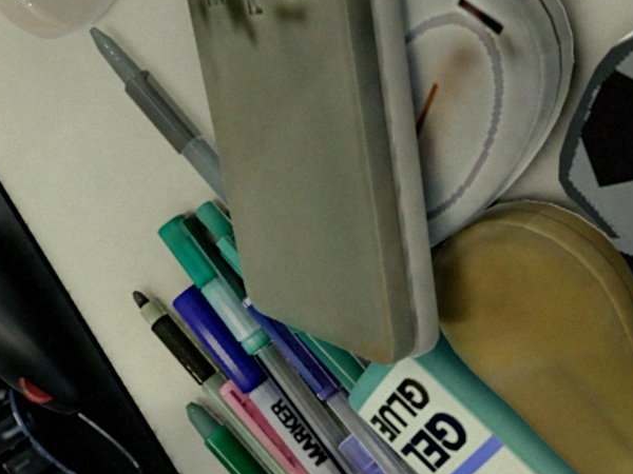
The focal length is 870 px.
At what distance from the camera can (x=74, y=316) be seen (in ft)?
1.26

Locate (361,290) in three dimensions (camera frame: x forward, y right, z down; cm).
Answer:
(20.0, 1.0, 1.2)

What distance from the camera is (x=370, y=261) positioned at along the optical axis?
0.19m

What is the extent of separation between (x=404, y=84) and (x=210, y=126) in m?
0.10

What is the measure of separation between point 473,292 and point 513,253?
0.68 inches

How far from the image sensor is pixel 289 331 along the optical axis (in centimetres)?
27.7

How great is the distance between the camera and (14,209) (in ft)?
1.24

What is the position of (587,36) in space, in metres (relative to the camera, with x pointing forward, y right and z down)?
(0.178, 0.054, -0.040)

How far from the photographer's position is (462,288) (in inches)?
8.25

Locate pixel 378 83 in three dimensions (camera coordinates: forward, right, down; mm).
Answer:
(181, 13, -31)

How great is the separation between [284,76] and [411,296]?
5.8 cm

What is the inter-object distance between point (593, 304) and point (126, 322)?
0.738 ft

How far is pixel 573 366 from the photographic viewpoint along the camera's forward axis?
0.650 feet

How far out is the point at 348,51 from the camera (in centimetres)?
17.7

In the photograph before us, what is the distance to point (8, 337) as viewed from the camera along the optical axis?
1.271 feet

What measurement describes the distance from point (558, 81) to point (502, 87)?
0.01 m

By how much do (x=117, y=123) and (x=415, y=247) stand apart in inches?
5.72

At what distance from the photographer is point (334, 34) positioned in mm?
179
